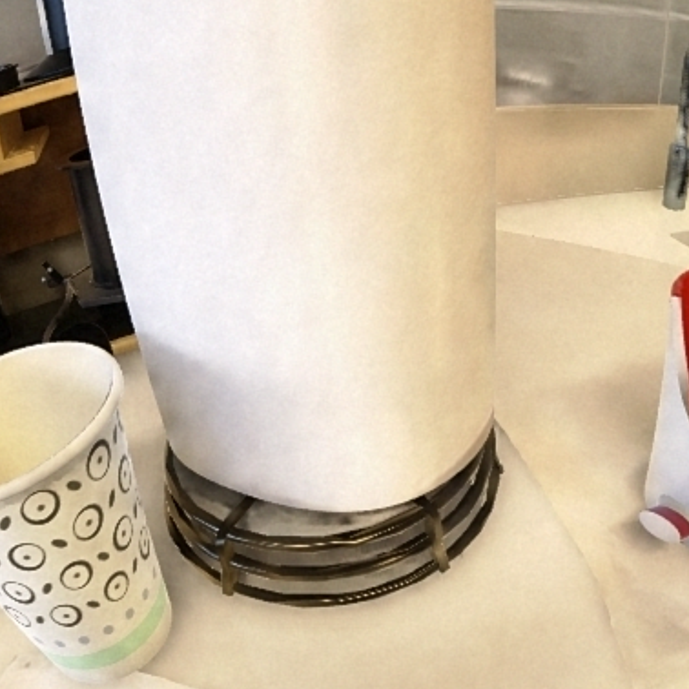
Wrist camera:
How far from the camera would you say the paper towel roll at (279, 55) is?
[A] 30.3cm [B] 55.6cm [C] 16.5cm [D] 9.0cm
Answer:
C
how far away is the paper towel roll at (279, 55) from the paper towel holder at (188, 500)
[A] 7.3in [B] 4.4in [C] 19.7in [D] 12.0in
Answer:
A
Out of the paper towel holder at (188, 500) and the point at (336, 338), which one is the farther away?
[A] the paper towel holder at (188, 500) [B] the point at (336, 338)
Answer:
A
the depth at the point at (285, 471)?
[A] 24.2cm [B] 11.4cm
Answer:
A
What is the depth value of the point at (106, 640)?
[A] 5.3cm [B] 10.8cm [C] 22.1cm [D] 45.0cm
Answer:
C
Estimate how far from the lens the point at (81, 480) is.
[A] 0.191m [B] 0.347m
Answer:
A
